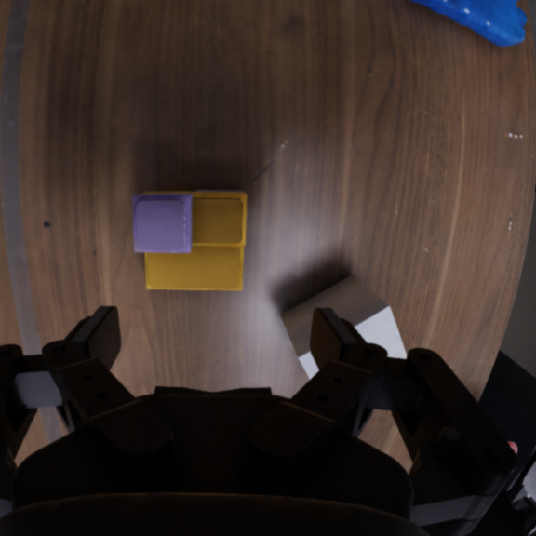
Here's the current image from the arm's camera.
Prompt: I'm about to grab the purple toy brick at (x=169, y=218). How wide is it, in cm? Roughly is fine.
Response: 3

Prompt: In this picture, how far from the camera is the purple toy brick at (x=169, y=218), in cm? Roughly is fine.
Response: 18

